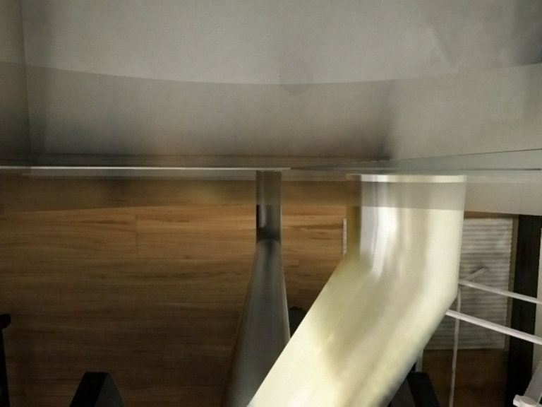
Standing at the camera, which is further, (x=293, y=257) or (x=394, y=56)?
(x=293, y=257)

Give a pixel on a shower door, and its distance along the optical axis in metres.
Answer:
(466, 160), 0.093 metres

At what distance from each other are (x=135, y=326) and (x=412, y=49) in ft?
4.187

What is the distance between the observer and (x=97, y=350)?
48.00 inches

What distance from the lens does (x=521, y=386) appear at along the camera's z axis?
114.7cm

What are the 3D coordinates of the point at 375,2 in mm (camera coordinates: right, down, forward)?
(312, -598, 1034)

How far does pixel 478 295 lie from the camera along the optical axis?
1182mm

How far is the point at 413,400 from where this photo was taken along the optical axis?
0.310 feet

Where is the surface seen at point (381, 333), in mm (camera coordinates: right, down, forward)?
(16, 19, 52)

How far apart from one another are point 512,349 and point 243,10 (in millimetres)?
1421

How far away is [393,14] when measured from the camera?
1037 mm

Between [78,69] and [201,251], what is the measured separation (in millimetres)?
680

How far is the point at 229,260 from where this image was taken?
3.886 feet

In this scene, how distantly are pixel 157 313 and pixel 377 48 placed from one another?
3.673 ft

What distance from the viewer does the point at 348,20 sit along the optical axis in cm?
104.0

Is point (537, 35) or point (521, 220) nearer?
point (537, 35)

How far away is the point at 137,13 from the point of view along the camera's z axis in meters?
1.041

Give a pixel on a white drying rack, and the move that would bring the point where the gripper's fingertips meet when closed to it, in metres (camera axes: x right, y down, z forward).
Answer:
[470, 319], offset (0.438, 0.204, 0.637)

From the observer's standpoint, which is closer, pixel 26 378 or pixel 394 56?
pixel 394 56
